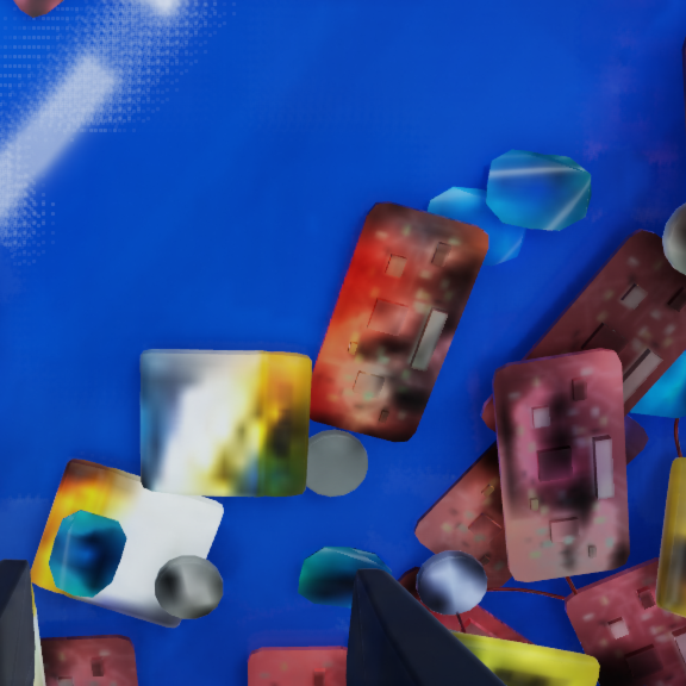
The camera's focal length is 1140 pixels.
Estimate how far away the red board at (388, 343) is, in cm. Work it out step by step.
True size ~ 3.3 cm
Opposite edges: (358, 432), (433, 213)
Apparent size = sqrt((433 - 358)**2 + (432 - 213)**2) = 231 px
Depth = focal length * true size / apparent size = 1140 * 3.3 / 231 = 16.3 cm
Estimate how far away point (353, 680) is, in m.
0.114
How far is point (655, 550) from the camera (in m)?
0.168
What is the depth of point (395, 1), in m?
0.143
